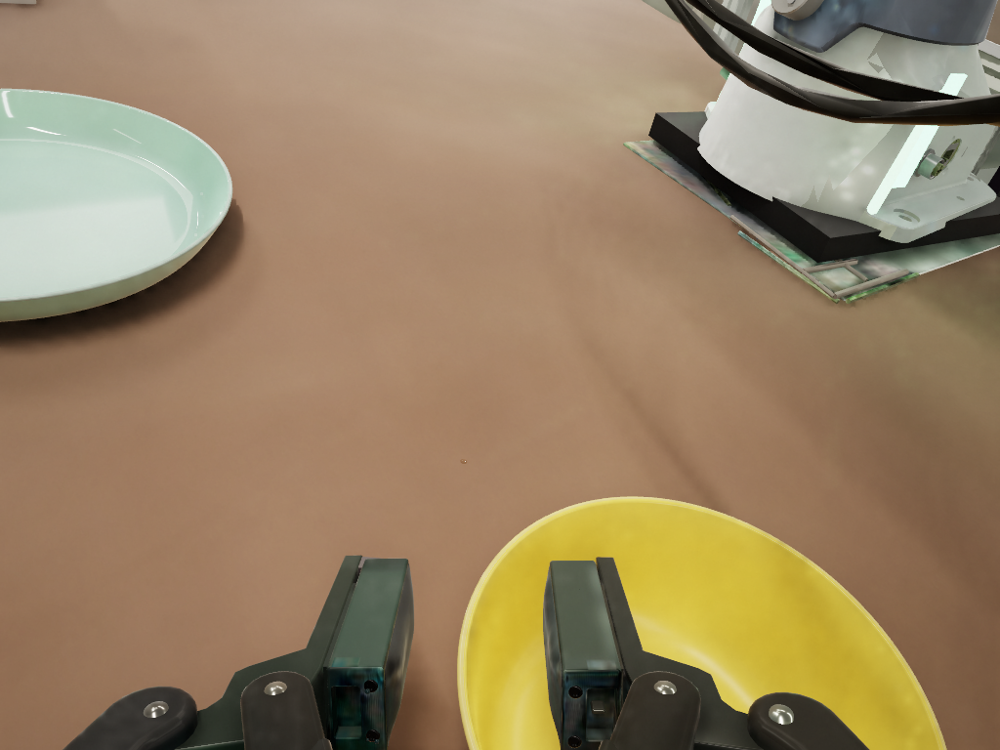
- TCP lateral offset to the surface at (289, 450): 7.0 centimetres left
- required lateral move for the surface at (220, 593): left
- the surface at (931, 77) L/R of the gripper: right
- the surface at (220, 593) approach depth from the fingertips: 3.7 centimetres
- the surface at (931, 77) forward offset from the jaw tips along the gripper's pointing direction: 29.1 centimetres
